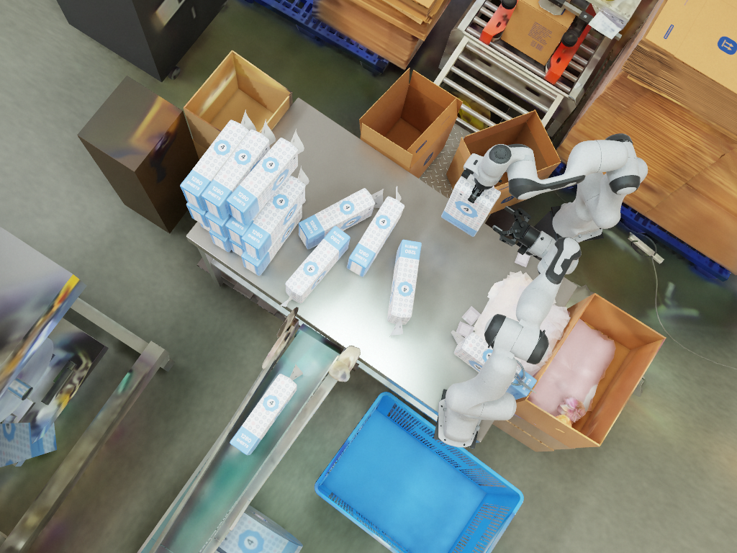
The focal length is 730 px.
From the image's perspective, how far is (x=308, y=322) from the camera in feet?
9.808

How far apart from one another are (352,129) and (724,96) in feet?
6.336

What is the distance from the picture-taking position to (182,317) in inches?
146.77

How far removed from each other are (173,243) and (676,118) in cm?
250.6

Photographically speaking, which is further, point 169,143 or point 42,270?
point 169,143

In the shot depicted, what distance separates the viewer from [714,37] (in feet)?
9.284

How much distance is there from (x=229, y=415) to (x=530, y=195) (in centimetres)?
198.4

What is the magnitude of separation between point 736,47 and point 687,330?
1.669m

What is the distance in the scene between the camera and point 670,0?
9.360ft

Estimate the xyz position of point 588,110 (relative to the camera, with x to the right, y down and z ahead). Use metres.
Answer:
(1.051, -0.793, 3.474)

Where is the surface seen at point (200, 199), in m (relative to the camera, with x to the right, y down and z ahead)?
(-0.603, -0.278, 2.611)

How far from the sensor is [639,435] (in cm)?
379.6

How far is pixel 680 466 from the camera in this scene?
3.775 metres

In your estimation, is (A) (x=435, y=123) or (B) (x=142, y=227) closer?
(A) (x=435, y=123)

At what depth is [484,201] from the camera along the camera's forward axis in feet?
8.707

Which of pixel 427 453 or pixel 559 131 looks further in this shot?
pixel 559 131

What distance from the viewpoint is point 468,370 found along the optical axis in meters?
2.999
